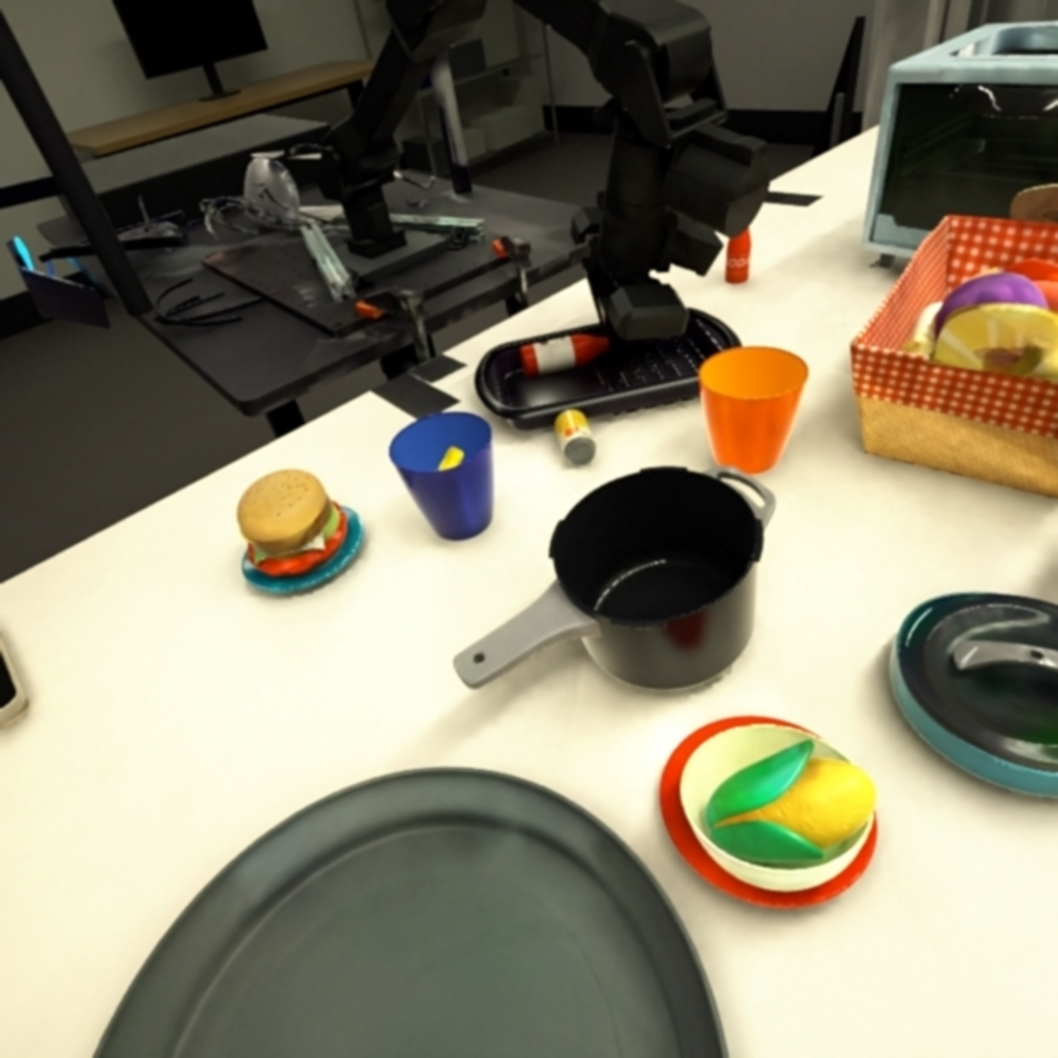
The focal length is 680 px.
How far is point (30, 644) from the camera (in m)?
0.524
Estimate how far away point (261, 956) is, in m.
0.323
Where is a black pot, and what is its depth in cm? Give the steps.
Position in the image: (690, 590)
Edge pixels: (614, 478), (614, 677)
Apparent span = 677 - 478 = 199 px
Actual span ≈ 12.0 cm
Depth = focal length · actual span / apparent span = 680 · 12.0 / 199 = 41.0 cm
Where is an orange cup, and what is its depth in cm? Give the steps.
Position in the image: (755, 411)
Edge pixels: (700, 390), (794, 421)
Apparent span = √((794 - 700)² + (421 - 390)²) = 99 px
Actual span ≈ 7.4 cm
Depth = focal length · actual span / apparent span = 680 · 7.4 / 99 = 50.8 cm
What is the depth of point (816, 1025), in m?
0.278
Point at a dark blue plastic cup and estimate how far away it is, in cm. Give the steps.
Position in the image: (470, 504)
Edge pixels: (441, 412), (441, 538)
Apparent span = 538 - 412 = 126 px
Actual span ≈ 9.8 cm
Depth = focal length · actual span / apparent span = 680 · 9.8 / 126 = 52.9 cm
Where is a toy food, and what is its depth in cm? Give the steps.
Position in the image: (763, 803)
Edge pixels: (717, 845), (865, 772)
Apparent span = √((865 - 717)² + (845 - 772)²) = 165 px
Actual span ≈ 7.4 cm
Depth = focal length · actual span / apparent span = 680 · 7.4 / 165 = 30.5 cm
